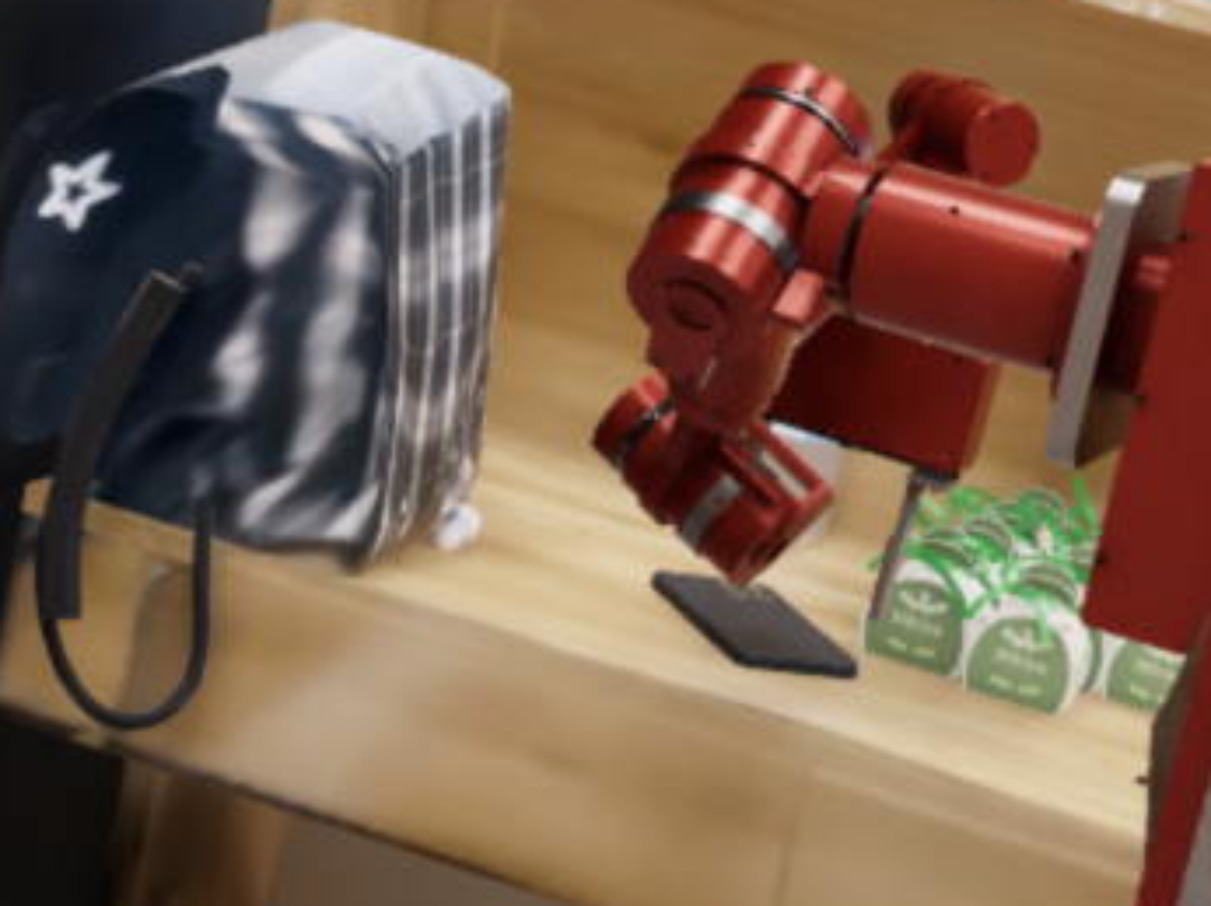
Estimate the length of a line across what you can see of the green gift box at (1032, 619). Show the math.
True span ≈ 9.8 cm
Edges: (1008, 702), (1049, 563)
Apparent span = √((1049 − 1008)² + (702 − 563)²) = 145 px
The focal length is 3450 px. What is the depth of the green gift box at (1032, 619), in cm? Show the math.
Depth = focal length × true span / apparent span = 3450 × 9.8 / 145 = 233.2 cm
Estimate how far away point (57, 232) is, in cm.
212.9
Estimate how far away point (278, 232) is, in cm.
211.8
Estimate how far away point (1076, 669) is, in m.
2.28
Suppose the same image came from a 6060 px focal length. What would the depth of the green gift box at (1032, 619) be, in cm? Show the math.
Depth = focal length × true span / apparent span = 6060 × 9.8 / 145 = 409.6 cm
